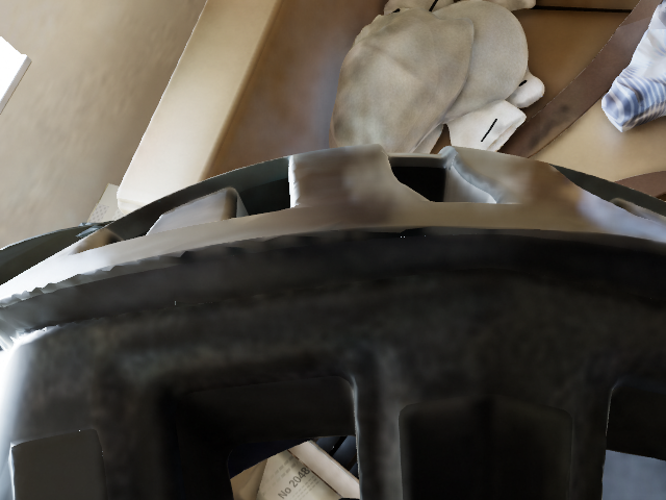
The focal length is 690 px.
Q1. How much distance separates the camera from the grey cap at 450,47 (inches)?
A1. about 33.2 inches

Q2. What depth would a depth sensor at the camera report for pixel 183,367 (inches)?
A2. about 3.4 inches

Q3. Find the real distance, not the image one, between pixel 260,180 and the grey cap at 450,47. I need it in inches.
A3. about 28.4 inches

